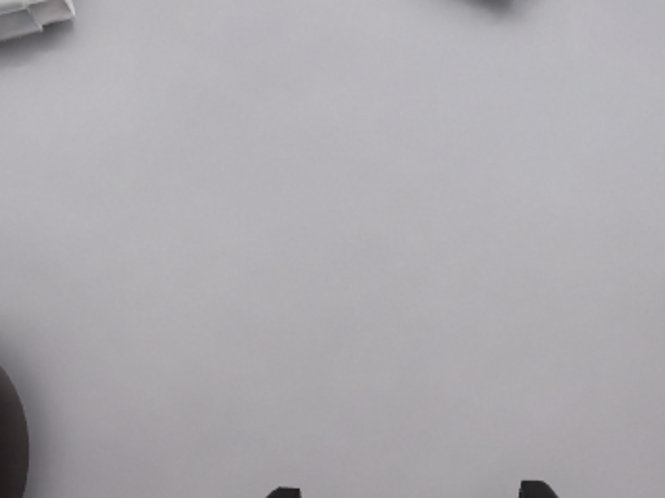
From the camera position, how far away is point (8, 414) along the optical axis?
180 millimetres

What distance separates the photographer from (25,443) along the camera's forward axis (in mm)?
186

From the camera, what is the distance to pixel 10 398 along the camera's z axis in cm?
18.4

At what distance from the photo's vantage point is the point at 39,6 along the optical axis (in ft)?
0.656
